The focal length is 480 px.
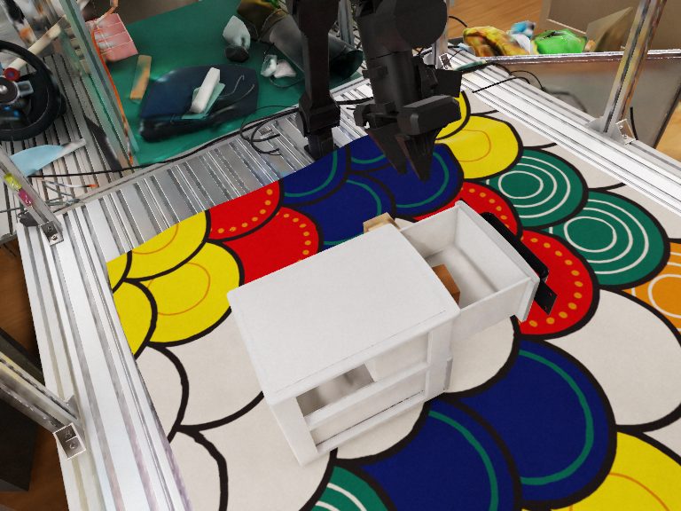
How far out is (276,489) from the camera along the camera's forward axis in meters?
0.624

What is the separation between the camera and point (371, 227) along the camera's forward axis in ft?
2.774

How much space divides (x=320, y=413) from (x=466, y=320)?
210 mm

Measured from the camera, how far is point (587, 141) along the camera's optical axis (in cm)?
101.4

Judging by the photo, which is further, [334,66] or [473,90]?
[334,66]

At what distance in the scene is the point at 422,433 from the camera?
25.57 inches

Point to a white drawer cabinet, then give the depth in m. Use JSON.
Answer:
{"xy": [371, 302], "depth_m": 0.558}

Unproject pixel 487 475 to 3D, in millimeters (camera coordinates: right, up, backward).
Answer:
(186, -279, -605)

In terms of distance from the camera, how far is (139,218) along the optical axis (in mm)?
1009

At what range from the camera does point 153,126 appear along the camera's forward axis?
130.2 centimetres

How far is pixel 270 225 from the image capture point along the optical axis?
0.949 meters

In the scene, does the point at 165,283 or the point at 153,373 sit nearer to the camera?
the point at 153,373

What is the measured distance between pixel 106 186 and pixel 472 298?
2.857ft

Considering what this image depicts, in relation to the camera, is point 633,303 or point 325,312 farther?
point 633,303

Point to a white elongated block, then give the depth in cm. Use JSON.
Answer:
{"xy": [197, 104], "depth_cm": 130.2}

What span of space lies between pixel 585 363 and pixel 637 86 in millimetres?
1028

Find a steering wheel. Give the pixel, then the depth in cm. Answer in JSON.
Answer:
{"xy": [30, 91], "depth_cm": 125.6}

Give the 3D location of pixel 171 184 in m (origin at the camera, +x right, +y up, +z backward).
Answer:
(-0.381, 0.161, -1.075)

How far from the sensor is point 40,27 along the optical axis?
73.63 inches

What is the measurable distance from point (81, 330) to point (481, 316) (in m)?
0.675
